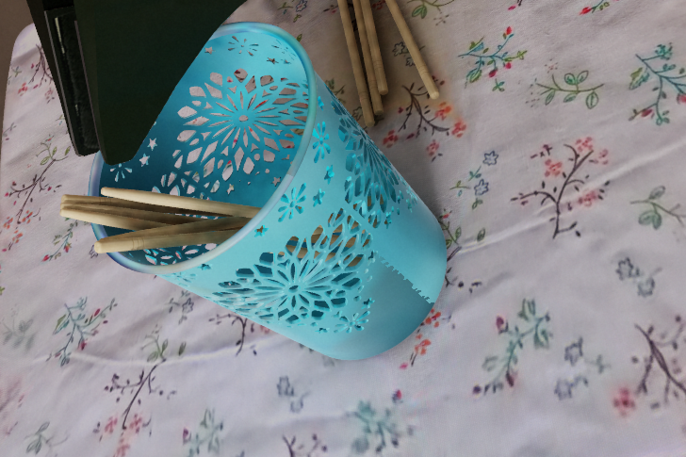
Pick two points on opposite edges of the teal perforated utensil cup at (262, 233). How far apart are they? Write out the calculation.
Physical span ~ 10.8 cm
Endpoints: (202, 296), (363, 131)
Span in the image = sqrt((363 - 202)**2 + (296 - 131)**2) = 231 px
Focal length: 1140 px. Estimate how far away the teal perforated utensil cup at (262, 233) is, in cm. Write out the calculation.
Depth = focal length * physical span / span in the image = 1140 * 10.8 / 231 = 53.3 cm
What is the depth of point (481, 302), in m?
0.582
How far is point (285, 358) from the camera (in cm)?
63.7
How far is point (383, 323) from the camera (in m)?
0.578
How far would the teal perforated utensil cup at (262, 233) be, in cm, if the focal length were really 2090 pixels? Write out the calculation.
Depth = focal length * physical span / span in the image = 2090 * 10.8 / 231 = 97.7 cm
